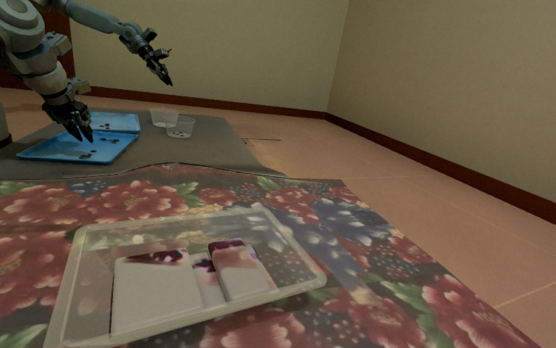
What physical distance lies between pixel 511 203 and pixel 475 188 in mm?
196

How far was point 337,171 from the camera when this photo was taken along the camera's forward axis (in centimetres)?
148.3

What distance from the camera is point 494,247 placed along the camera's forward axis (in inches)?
37.31

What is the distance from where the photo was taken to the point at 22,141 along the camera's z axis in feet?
2.529

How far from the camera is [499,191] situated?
1.443 metres

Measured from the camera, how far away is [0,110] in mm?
936

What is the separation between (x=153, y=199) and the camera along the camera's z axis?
576mm

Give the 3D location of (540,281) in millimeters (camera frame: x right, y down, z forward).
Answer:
(767, 314, 797)

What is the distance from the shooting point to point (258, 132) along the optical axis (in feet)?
6.903

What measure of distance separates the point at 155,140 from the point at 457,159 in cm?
169.8

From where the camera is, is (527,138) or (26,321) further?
(527,138)

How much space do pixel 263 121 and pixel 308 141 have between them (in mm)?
663

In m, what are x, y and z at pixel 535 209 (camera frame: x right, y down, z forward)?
(1.223, 0.167, 1.296)

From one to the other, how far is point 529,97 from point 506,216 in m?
0.609

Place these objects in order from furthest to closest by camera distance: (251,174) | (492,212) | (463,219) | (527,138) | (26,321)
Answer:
1. (527,138)
2. (492,212)
3. (463,219)
4. (251,174)
5. (26,321)

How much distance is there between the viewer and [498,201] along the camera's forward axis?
1.415 meters

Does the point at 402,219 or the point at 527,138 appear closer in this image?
the point at 402,219
